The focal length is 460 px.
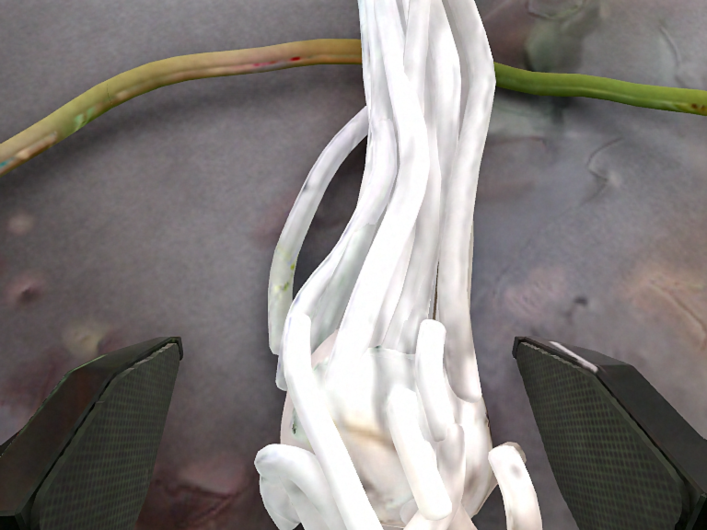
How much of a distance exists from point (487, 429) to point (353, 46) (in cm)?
11.2

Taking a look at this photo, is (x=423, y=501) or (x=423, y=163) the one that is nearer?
(x=423, y=501)

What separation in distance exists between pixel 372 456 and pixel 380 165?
64 millimetres

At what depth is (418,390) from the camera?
8.5 centimetres

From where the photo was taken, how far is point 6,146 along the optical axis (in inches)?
4.99

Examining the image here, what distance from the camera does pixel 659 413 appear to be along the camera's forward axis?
0.221 feet

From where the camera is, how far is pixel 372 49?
128 mm

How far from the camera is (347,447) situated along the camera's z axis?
3.26 inches

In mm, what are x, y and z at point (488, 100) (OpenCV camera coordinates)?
(32, -39, 109)

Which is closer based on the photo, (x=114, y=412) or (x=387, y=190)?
(x=114, y=412)

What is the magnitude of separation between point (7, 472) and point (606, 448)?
83 mm

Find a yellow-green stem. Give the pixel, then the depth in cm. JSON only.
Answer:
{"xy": [310, 55], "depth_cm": 13.8}

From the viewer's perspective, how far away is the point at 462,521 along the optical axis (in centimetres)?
7.6

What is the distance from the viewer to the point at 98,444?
0.218 feet

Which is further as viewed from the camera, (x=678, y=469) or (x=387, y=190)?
(x=387, y=190)

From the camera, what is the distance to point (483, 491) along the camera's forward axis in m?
0.086

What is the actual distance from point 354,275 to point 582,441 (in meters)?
0.055

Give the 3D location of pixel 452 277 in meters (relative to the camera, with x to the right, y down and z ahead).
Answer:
(0.021, 0.003, 0.096)
